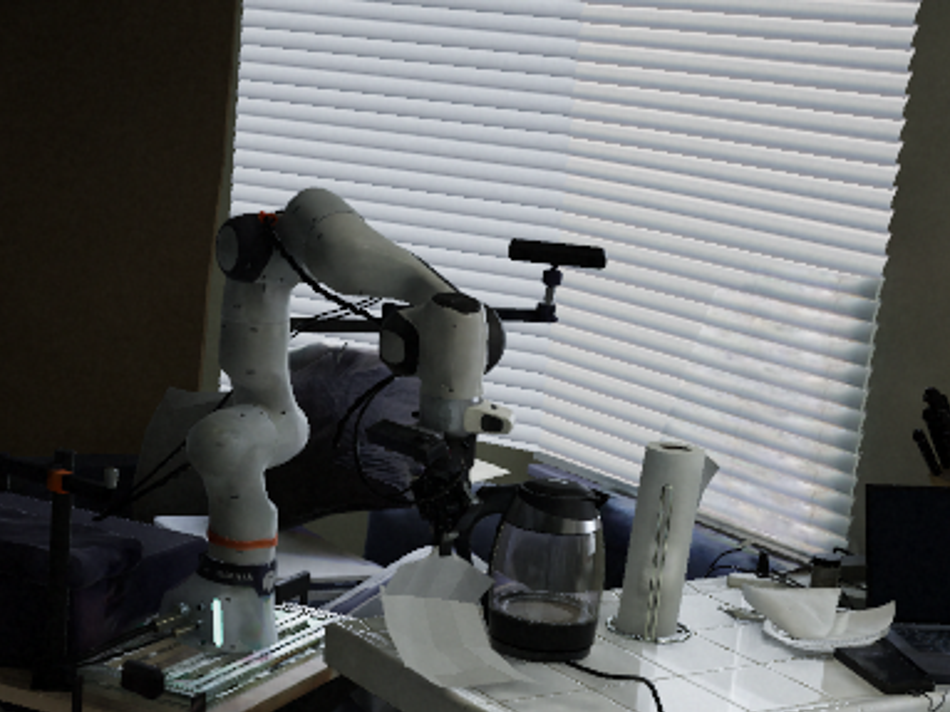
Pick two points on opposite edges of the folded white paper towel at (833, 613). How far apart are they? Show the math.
Actual size ≈ 20.1 cm
Opposite edges: (757, 610), (892, 617)
Apparent size = sqrt((892 - 757)^2 + (617 - 610)^2) = 135 px
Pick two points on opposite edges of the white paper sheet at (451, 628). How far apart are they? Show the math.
Actual size ≈ 19.3 cm
Opposite edges: (419, 560), (478, 684)
Apparent size = sqrt((478 - 419)^2 + (684 - 560)^2) = 137 px
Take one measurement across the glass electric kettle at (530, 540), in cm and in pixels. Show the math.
Actual size ≈ 24.0 cm
Opposite edges: (523, 651), (534, 479)
Apparent size = sqrt((534 - 523)^2 + (651 - 479)^2) = 172 px
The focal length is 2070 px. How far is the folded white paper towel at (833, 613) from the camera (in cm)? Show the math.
Distance from the camera = focal length * actual size / apparent size = 2070 * 20.1 / 135 = 308.2 cm
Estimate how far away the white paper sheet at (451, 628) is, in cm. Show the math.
Distance from the camera = focal length * actual size / apparent size = 2070 * 19.3 / 137 = 291.6 cm
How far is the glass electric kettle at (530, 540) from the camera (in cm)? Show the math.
Distance from the camera = focal length * actual size / apparent size = 2070 * 24.0 / 172 = 288.8 cm
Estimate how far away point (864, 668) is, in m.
2.923
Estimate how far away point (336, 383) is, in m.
4.452
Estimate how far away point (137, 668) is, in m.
3.121
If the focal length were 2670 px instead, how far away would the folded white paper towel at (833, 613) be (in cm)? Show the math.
Distance from the camera = focal length * actual size / apparent size = 2670 * 20.1 / 135 = 397.5 cm
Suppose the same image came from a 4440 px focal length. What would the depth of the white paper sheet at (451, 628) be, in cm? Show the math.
Distance from the camera = focal length * actual size / apparent size = 4440 * 19.3 / 137 = 625.5 cm
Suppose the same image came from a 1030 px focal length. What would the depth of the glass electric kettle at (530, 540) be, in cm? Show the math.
Distance from the camera = focal length * actual size / apparent size = 1030 * 24.0 / 172 = 143.7 cm
